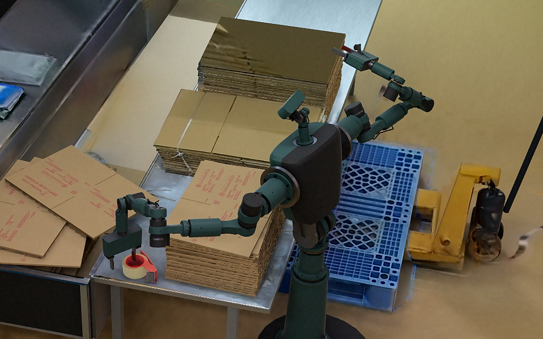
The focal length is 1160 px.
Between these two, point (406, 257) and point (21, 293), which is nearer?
point (21, 293)

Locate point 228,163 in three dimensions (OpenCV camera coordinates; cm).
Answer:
(-18.3, -2.6, 497.8)

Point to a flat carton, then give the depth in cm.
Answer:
(64, 248), 454.0 cm

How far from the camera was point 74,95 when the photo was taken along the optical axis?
5620 mm

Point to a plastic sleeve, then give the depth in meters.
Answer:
[24, 67], 5.367 meters

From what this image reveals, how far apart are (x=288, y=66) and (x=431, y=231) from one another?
119.2 centimetres

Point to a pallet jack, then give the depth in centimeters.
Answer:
[427,250], 571.0 centimeters

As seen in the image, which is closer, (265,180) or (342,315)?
(265,180)

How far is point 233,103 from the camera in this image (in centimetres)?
529.8

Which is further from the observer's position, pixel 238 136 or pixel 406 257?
pixel 406 257

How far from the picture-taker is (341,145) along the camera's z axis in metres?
4.453

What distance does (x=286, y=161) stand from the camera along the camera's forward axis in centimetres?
424.7

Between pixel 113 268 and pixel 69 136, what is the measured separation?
1.373 meters

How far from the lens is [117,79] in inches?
244.89

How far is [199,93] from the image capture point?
5.353 metres

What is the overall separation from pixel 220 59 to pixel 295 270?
118.3 cm

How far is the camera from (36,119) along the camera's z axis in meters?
5.251

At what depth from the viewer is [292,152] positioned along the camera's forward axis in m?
4.293

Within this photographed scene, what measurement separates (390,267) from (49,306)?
1.729m

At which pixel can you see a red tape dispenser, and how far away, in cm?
(139, 275), 446.6 cm

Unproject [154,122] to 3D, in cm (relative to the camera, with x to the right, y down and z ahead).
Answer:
(-60.4, -24.5, 597.9)
